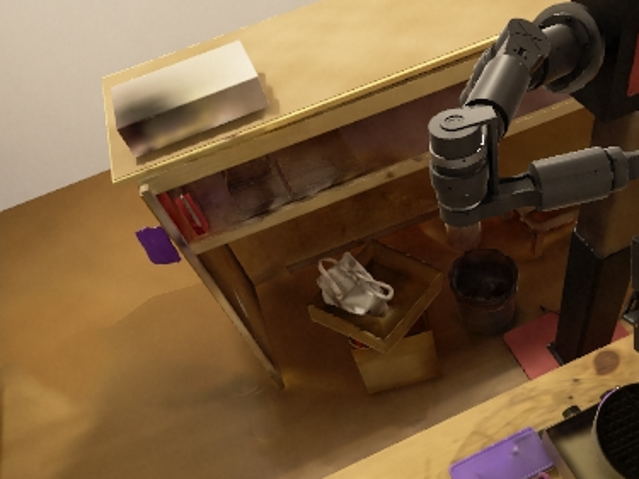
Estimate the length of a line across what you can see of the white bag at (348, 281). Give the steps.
True size: about 25.4 cm
Edge pixels: (322, 273), (391, 296)
Size in the image = sqrt((391 - 322)^2 + (296 - 273)^2) = 73 px
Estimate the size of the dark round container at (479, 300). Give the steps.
True size: about 36.4 cm
Edge pixels: (483, 249), (483, 331)
Size in the image = 331 - 249 = 82 px
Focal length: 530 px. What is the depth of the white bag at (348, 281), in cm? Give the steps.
Distance = focal length * true size / size in the image = 530 * 25.4 / 73 = 184.4 cm
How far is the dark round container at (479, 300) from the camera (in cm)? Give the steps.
Distance = focal length * true size / size in the image = 530 * 36.4 / 82 = 235.3 cm
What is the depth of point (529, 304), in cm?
243.9
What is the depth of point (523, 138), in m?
2.66
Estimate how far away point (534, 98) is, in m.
1.99
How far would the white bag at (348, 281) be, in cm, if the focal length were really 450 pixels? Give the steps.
Distance = focal length * true size / size in the image = 450 * 25.4 / 73 = 156.6 cm
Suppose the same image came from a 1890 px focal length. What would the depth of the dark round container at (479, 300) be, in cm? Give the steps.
Distance = focal length * true size / size in the image = 1890 * 36.4 / 82 = 839.0 cm
